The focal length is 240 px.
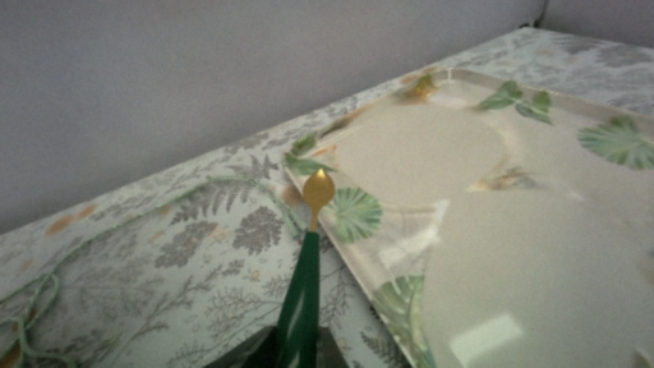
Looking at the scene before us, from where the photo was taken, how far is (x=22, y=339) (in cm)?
22.9

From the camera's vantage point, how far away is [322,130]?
33.3cm

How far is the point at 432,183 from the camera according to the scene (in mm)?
242

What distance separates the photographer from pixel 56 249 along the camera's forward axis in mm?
327

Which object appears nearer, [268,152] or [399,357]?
[399,357]

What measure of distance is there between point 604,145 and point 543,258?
0.487 feet

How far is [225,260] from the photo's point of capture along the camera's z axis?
0.247m

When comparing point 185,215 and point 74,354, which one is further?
point 185,215

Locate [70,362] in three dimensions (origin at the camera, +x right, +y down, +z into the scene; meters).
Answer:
(-0.223, 0.155, 0.207)

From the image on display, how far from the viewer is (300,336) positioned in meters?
0.097

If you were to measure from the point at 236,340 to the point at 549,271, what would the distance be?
0.781 ft

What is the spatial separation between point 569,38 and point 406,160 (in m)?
0.371

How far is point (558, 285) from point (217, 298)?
26.6 centimetres

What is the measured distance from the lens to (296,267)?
4.81 inches

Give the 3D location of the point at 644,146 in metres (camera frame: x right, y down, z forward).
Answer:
(0.284, -0.034, 0.213)

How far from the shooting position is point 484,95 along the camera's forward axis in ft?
1.050

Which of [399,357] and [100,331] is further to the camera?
[100,331]

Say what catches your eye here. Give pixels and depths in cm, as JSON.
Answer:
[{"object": "spoon", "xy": [298, 352], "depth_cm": 9.3}]
